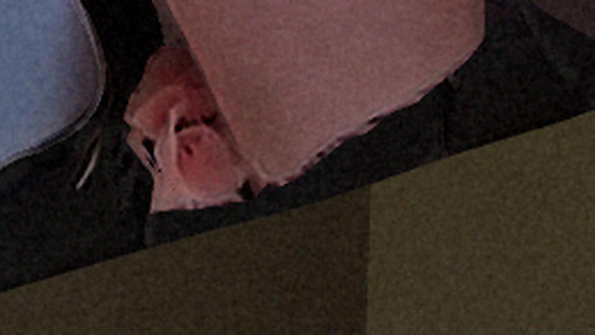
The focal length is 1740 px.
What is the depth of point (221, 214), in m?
0.392
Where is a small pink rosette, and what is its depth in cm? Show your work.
Location: (184, 164)
Edge pixels: (140, 81), (213, 206)
Apparent size = √((213 − 140)² + (206 − 81)²) = 145 px
Physical size ≈ 2.8 cm
Distance from the camera = focal length × physical size / apparent size = 1740 × 2.8 / 145 = 33.6 cm
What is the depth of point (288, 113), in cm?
32.5
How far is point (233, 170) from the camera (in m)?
0.339
